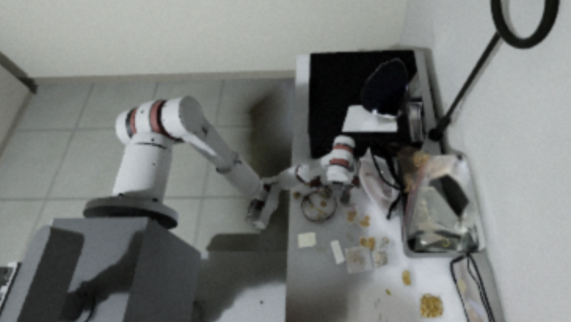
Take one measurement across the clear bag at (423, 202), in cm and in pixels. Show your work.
Real span ≈ 11.2 cm
Endpoints: (407, 199), (451, 207)
Span in the image = √((451 - 407)² + (207 - 199)²) = 45 px
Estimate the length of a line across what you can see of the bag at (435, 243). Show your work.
Real span ≈ 11.8 cm
Endpoints: (416, 241), (464, 247)
Span in the image = √((464 - 416)² + (247 - 241)²) = 48 px
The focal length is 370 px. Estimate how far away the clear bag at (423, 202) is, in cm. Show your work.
Distance from the camera = focal length · real span / span in the image = 370 · 11.2 / 45 = 92.1 cm
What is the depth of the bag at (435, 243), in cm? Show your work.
Distance from the camera = focal length · real span / span in the image = 370 · 11.8 / 48 = 91.0 cm
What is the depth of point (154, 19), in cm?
202.4
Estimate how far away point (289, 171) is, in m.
0.957
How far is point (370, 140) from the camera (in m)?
1.137
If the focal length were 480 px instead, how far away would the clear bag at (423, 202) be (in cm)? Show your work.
Distance from the camera = focal length · real span / span in the image = 480 · 11.2 / 45 = 119.5 cm
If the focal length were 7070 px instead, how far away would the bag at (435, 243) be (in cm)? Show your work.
Distance from the camera = focal length · real span / span in the image = 7070 · 11.8 / 48 = 1738.0 cm
